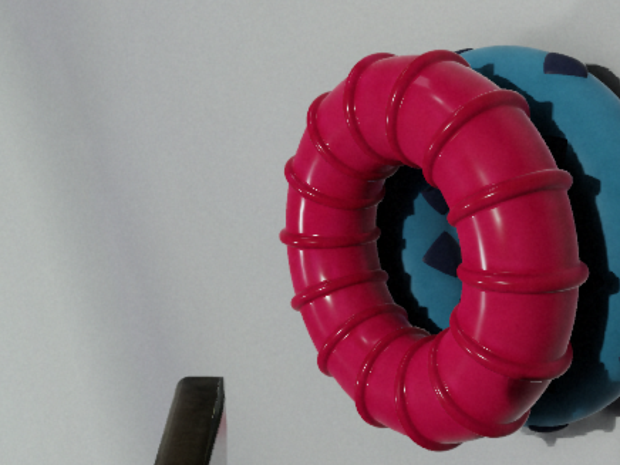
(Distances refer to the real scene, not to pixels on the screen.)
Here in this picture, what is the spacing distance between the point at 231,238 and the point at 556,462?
0.568ft

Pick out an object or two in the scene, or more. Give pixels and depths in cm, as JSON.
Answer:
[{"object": "pink ring", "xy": [512, 269], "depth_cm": 20.1}]

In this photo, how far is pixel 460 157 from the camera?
20.7 centimetres

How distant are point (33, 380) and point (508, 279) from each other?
48.6cm

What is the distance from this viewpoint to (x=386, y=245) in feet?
0.893

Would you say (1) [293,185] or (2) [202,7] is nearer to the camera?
(1) [293,185]

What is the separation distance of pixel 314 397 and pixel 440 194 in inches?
4.93

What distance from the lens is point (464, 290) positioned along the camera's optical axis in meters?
0.213

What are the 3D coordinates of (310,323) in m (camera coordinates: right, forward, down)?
(0.000, 0.260, 0.024)

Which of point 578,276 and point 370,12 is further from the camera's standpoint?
point 370,12

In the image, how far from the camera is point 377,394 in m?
0.240

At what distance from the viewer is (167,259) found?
0.449 metres

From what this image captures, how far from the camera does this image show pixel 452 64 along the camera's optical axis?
22.0cm

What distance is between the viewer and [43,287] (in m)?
0.590

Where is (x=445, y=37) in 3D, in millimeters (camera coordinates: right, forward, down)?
(39, 282, -55)

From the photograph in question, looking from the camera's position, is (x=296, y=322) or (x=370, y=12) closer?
(x=370, y=12)

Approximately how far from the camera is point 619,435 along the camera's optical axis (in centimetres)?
25.1

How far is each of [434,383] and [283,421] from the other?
17.3 centimetres
